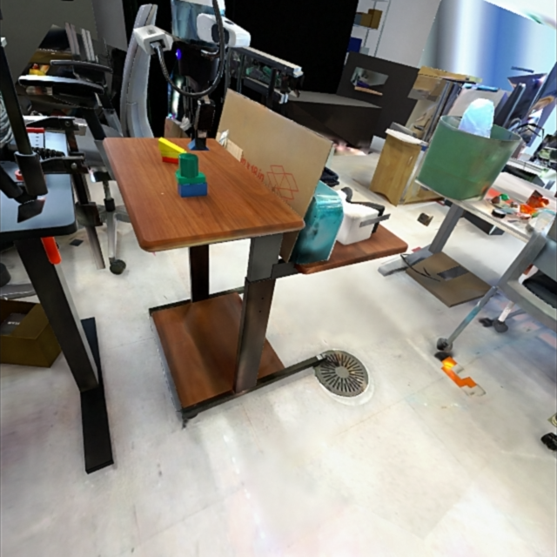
Give me the range from the camera to the spot at pixel column 218, row 382. Use cm.
Answer: 113.0 centimetres
Could you work out the distance between the green bin at pixel column 453, row 150 and the grey chair at pixel column 534, row 296? Use cm.
Answer: 67.0 centimetres
Tell me if the grey chair at pixel column 534, row 296 is beyond 280 centimetres from the camera.
Answer: no
For the spot at pixel column 34, row 348 and the green bin at pixel column 453, row 150, which is farther from the camera?
Answer: the green bin at pixel column 453, row 150
How far back from the lens is the spot at pixel column 119, row 147? Use cm.
Answer: 88.3 centimetres
Is it the spot at pixel column 171, row 171 or the spot at pixel column 476, row 128 that's farther from the camera?
Answer: the spot at pixel column 476, row 128
Give the depth of the spot at pixel column 261, row 184 relative to the camera. Use cm.
Answer: 82.3 centimetres
Estimate how far from the lens the spot at pixel column 66, row 291 is. Use cm.
Answer: 83.6 centimetres
